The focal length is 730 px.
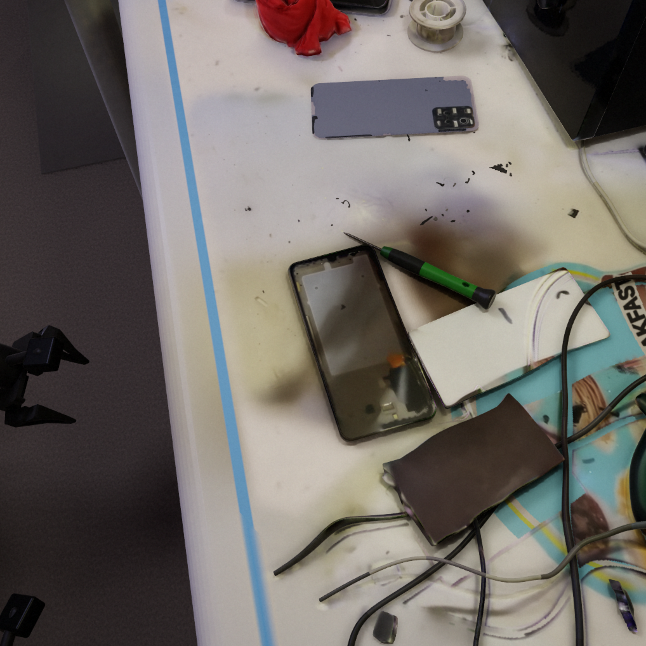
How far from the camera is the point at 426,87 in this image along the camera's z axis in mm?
725

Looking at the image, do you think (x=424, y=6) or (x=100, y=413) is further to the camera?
(x=100, y=413)

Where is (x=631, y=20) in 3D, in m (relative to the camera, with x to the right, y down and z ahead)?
(0.238, -0.233, 0.564)

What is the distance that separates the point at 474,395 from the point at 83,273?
1.112 meters

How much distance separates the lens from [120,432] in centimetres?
132.7

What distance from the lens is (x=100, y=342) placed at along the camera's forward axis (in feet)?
4.632

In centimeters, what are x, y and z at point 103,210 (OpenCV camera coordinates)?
(-46.7, -24.0, 155.8)

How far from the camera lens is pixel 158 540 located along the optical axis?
48.66 inches

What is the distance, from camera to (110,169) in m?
1.610

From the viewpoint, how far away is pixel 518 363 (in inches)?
22.83

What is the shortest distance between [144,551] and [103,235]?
659mm

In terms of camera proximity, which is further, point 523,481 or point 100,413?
point 100,413

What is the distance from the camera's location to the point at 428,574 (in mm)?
510

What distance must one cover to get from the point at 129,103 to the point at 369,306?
752 millimetres

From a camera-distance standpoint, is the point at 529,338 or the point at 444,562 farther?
the point at 529,338

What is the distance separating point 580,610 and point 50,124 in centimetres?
155.7

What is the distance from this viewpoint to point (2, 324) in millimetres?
1435
